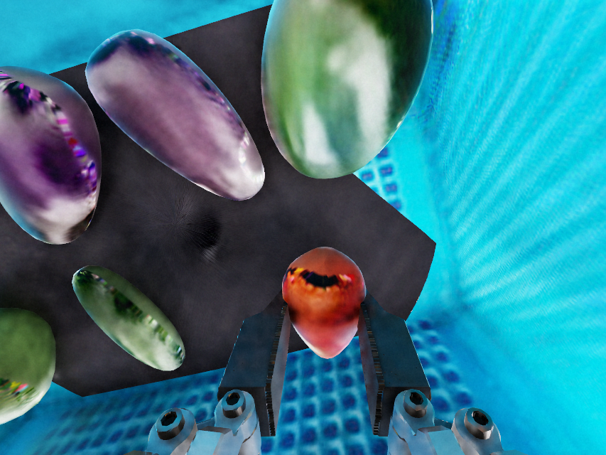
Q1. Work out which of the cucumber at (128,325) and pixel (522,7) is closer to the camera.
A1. It looks like pixel (522,7) is nearer.

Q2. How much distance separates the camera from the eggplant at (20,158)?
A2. About 11.6 cm.

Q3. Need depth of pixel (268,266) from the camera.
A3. It's roughly 16.6 cm from the lens.

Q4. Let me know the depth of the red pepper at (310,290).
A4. 9.7 cm or so.

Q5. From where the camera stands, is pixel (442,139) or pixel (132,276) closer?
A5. Closer: pixel (442,139)

